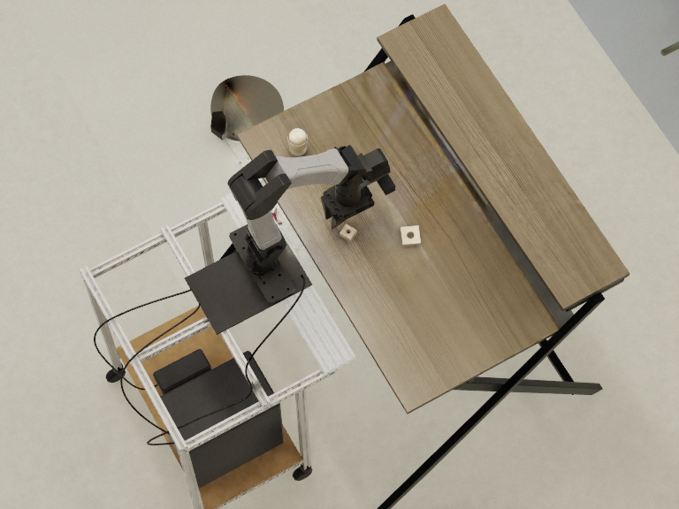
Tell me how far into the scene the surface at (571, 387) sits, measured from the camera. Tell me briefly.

Approximately 4.62 m.

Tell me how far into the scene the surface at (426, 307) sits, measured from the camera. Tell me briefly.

4.13 m.

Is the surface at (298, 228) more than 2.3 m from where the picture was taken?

yes

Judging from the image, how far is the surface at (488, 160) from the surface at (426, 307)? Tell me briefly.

Roughly 0.36 m.

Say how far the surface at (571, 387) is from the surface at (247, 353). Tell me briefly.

About 0.86 m, straight-line.

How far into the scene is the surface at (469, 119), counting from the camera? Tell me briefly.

Its depth is about 4.17 m.

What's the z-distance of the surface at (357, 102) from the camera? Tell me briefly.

Its depth is about 4.34 m.

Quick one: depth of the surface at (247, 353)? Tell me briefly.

The camera is 4.35 m from the surface at (247, 353).

